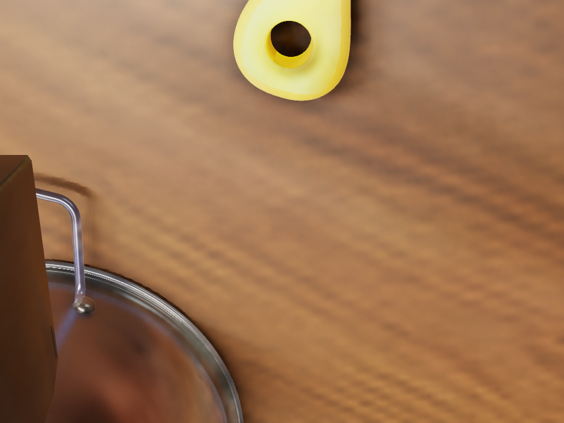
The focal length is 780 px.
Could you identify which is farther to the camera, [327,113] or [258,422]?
[258,422]

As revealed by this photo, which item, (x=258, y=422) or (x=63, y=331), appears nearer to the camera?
(x=63, y=331)

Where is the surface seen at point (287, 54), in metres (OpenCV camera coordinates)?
(0.001, -0.033, 0.165)

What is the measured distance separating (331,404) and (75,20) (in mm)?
111

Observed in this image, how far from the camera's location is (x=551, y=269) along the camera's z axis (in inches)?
7.11

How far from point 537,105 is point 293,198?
0.057 m

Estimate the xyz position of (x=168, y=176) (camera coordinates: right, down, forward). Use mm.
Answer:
(-26, -8, 177)

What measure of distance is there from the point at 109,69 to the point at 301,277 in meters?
0.065

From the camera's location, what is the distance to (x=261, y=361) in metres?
0.195

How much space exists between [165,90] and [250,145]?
0.022 m

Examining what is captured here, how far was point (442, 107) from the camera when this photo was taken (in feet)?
0.548

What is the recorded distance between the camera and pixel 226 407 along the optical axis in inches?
7.73

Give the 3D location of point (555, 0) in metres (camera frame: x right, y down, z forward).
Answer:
(0.056, -0.043, 0.157)

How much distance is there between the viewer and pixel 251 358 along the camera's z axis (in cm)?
19.5

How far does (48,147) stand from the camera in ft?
0.577

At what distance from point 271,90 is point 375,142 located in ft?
0.103

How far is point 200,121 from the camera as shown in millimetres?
171

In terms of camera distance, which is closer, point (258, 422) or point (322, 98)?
point (322, 98)

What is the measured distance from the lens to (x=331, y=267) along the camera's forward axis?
0.184 meters

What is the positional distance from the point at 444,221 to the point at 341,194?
25mm

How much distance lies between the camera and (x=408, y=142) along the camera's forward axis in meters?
0.171
